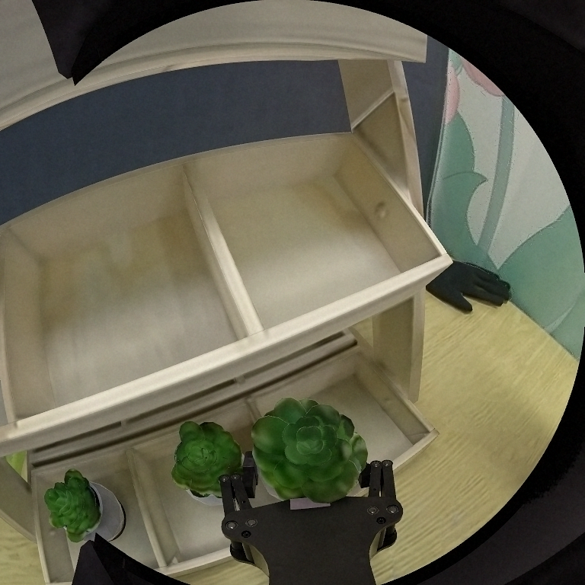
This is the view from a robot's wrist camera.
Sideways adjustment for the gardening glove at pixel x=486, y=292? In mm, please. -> The sideways correction needed to align the end effector with the gardening glove at pixel x=486, y=292 is 331 mm right.
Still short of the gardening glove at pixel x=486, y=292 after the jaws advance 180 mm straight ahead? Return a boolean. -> true
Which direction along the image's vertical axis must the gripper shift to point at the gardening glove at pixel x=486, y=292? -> The gripper, to aim squarely at the gardening glove at pixel x=486, y=292, must move in the image up.
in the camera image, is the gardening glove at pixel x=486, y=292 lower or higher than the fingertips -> The gardening glove at pixel x=486, y=292 is higher in the camera image.
